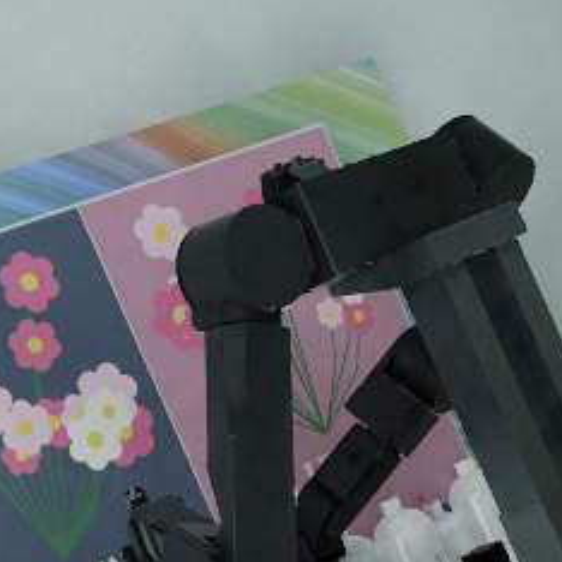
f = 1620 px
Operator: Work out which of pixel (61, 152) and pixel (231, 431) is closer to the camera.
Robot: Pixel (231, 431).
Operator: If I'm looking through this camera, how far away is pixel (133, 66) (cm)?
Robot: 260 centimetres.
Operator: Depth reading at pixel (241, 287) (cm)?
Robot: 178 centimetres.
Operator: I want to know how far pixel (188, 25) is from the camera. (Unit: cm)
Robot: 268 centimetres.
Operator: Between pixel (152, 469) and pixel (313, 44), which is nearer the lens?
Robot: Pixel (152, 469).
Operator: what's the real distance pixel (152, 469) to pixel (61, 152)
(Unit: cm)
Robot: 50 centimetres.
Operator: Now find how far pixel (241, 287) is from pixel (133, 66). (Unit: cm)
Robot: 90 centimetres.
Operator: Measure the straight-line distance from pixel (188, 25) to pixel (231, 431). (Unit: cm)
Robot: 109 centimetres.
